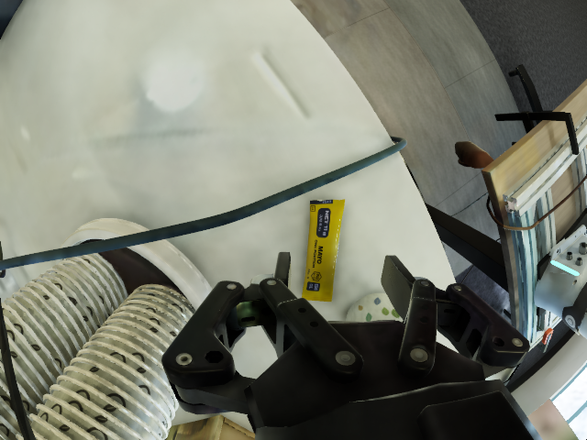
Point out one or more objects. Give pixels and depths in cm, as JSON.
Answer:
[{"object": "yellow packet", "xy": [315, 285], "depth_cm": 23.0}, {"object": "cable", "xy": [297, 189], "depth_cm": 14.1}]

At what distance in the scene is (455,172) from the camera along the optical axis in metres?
1.052

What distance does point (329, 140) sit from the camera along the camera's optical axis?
0.200 m

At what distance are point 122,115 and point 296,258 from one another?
0.711 ft

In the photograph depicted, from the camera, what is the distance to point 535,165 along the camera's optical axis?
321 mm

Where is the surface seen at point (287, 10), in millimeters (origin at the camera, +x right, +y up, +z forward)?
(-5, 179, 166)

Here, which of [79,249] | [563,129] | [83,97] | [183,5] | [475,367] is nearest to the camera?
[475,367]

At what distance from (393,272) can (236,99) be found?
0.175 metres

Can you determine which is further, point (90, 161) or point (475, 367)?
point (90, 161)

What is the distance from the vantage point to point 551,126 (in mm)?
298

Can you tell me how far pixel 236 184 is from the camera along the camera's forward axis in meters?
0.211

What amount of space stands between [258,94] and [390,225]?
161 mm

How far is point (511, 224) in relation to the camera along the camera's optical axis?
1.143ft

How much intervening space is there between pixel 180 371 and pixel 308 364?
1.58 inches

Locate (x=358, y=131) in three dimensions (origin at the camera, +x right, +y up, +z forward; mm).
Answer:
(53, 73, 198)

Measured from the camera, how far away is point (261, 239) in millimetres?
225

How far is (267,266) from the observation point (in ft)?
0.763

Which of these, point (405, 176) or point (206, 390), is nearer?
point (206, 390)
